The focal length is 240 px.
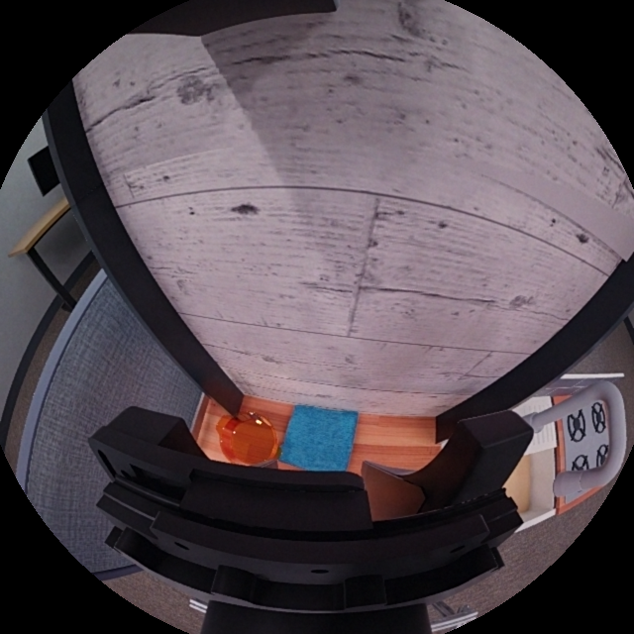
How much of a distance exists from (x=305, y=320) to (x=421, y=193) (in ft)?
0.349

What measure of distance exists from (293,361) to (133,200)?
0.180 metres

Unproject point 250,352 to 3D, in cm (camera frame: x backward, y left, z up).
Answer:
(-21.4, 6.3, -3.3)

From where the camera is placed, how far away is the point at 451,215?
0.080 metres

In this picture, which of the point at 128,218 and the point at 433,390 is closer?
the point at 128,218

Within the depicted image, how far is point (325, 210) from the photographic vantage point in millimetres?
90

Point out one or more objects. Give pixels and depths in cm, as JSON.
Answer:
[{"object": "blue cloth", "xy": [303, 443], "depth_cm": 31.0}, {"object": "tap spout", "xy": [543, 415], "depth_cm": 22.0}]

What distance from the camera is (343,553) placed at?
0.060 feet

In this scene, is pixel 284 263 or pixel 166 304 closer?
pixel 284 263

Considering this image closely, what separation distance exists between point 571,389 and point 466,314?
547mm

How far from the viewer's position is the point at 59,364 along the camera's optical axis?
4.84 inches

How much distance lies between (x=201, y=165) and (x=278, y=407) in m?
0.345

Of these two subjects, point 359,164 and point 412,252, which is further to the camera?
point 412,252

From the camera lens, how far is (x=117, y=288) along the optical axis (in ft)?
0.379

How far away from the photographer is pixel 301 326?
164 mm

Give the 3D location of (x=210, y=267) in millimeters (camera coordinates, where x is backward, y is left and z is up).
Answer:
(-128, 63, 29)

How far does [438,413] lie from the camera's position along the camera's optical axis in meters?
0.318

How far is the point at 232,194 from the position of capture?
0.088m
